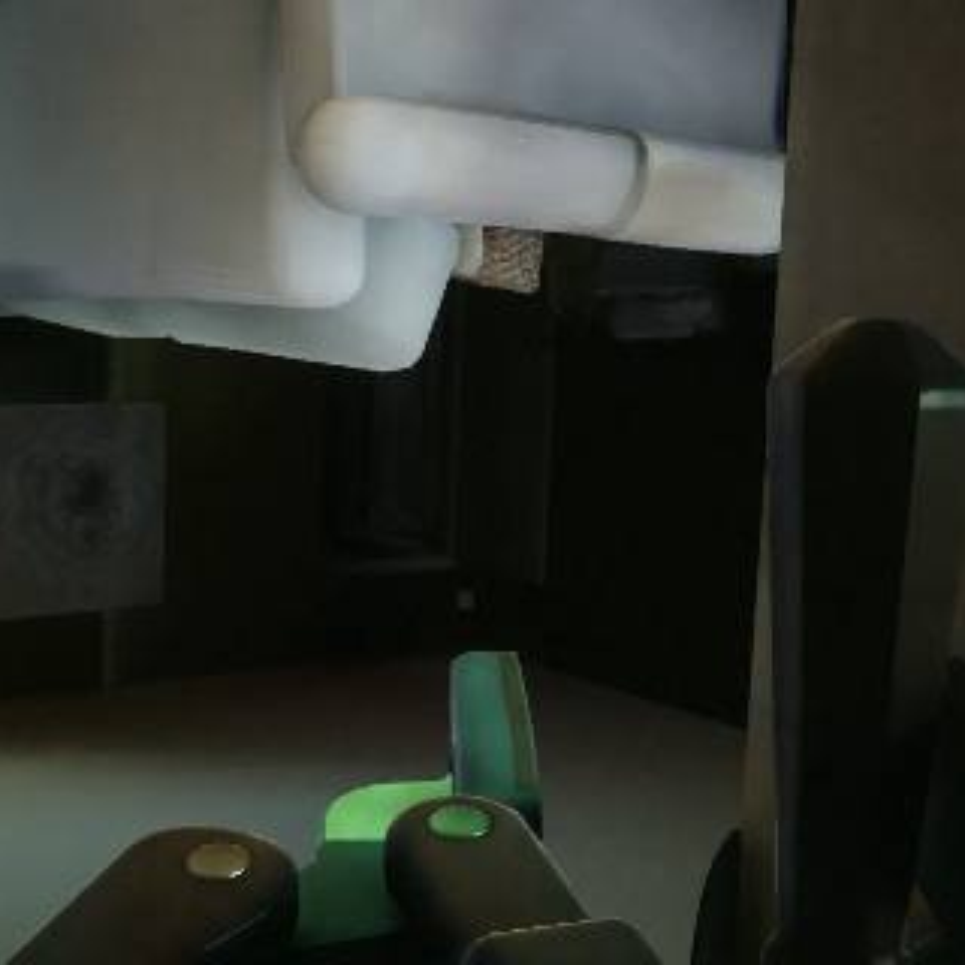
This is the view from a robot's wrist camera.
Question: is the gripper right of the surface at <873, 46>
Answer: No.

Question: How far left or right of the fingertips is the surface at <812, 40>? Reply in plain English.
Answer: I need to move sideways to line up with the surface at <812, 40>, and the move is 2.6 cm to the right.

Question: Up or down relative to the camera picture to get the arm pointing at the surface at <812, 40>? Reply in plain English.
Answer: To be aimed dead at the surface at <812, 40>, I should move in my camera view up.

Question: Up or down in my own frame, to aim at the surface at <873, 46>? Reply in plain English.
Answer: Going by the hand-eye camera, the hand must shift toward the surface at <873, 46> up.

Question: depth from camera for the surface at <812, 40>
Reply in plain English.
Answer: The surface at <812, 40> has a depth from the camera of 22.5 cm.

